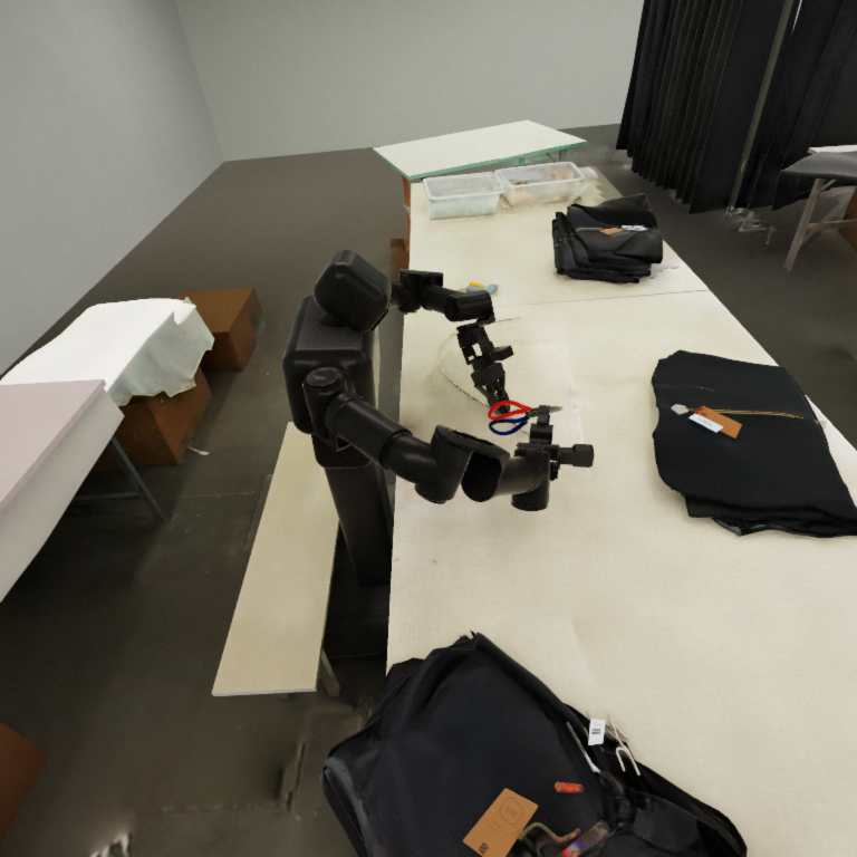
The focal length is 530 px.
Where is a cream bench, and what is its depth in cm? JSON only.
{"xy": [287, 584], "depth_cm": 158.6}
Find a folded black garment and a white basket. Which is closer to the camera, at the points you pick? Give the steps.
Folded black garment: pixel (437, 764), depth ~ 81.4 cm
White basket: pixel (449, 209), depth ~ 282.1 cm
Comparison: 81.4 < 282.1
Closer to the camera: folded black garment
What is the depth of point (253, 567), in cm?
164.2
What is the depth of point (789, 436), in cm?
134.4
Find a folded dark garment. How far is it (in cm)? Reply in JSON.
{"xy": [762, 411], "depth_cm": 141.1}
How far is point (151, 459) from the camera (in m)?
2.658
